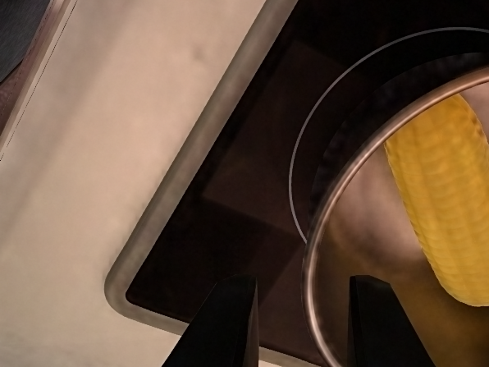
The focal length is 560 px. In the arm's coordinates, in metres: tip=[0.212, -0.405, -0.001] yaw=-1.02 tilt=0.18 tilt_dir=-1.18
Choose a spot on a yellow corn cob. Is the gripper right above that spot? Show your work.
Yellow corn cob: at (447, 135)
Spot straight below the gripper: (274, 185)
Offset right in the picture ≈ 0.047 m
Offset up in the picture ≈ 0.030 m
Picture right, in the arm's axes = (cos(yaw), sin(yaw)) = (cos(-1.02), sin(-1.02)) = (0.523, -0.852)
Picture up, in the arm's axes = (-sin(yaw), cos(yaw)) = (0.852, 0.523)
Move = offset right × picture right + offset up × picture up = 0.047 × (0.523, -0.852) + 0.030 × (0.852, 0.523) = (0.050, -0.024) m
Target = tip + move = (0.212, -0.405) + (0.050, -0.024) = (0.262, -0.429) m
Length of the move = √(0.050² + (-0.024)²) = 0.055 m
Lined up (within 0.02 m)? 0.055 ≥ 0.02, so no
